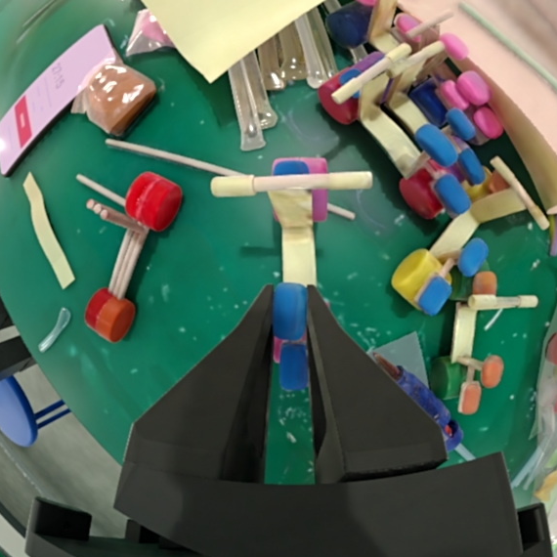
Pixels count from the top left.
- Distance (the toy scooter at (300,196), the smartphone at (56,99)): 0.26m
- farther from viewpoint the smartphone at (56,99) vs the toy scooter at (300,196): the smartphone
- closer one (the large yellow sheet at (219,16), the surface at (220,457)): the surface at (220,457)
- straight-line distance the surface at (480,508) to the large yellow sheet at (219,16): 0.28m
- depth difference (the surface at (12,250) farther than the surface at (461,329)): 0.03m
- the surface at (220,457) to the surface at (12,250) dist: 0.30m
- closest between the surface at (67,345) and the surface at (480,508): the surface at (480,508)
